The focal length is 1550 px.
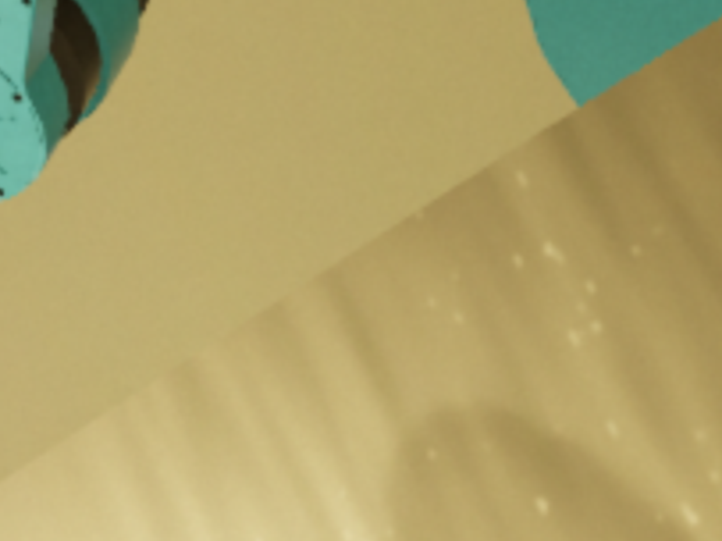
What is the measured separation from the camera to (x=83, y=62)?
598 mm

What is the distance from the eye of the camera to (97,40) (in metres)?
0.61

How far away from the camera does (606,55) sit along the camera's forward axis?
4.474 ft

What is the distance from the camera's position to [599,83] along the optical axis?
4.472ft
